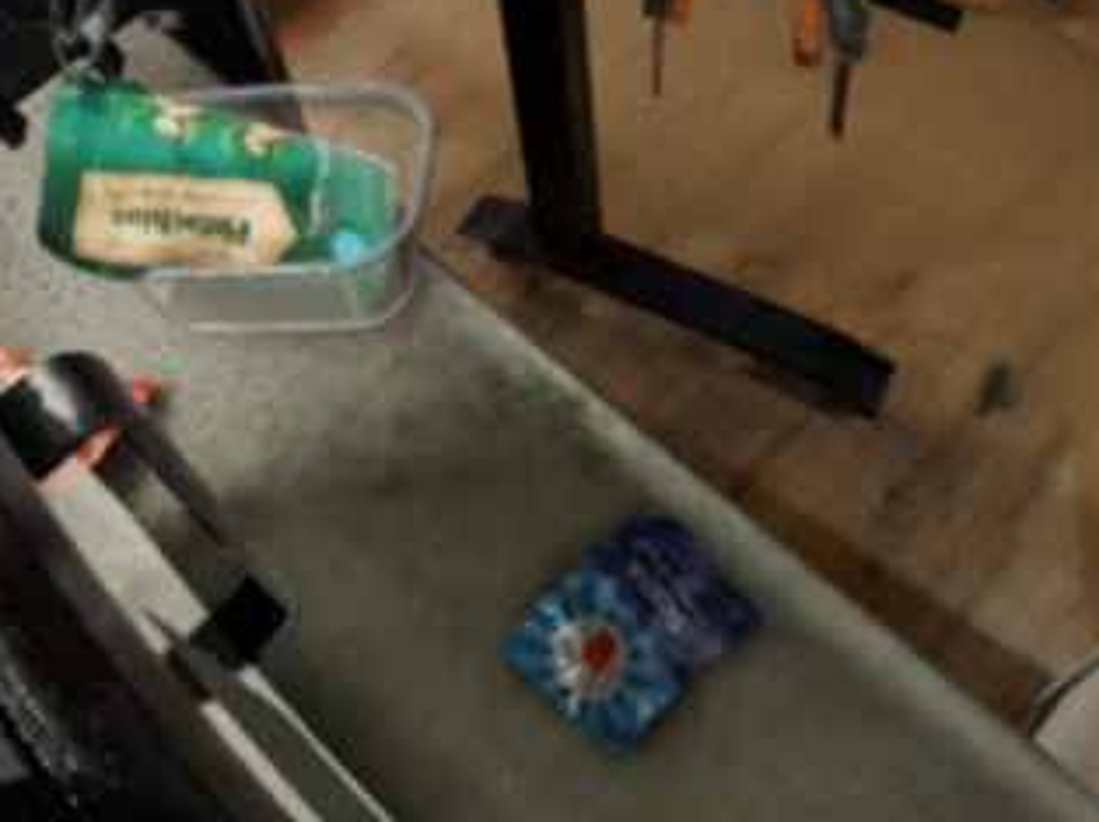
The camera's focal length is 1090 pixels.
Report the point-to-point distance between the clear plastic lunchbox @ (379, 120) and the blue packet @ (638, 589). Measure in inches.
11.8 inches
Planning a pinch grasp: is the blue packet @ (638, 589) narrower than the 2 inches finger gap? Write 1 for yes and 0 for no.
0
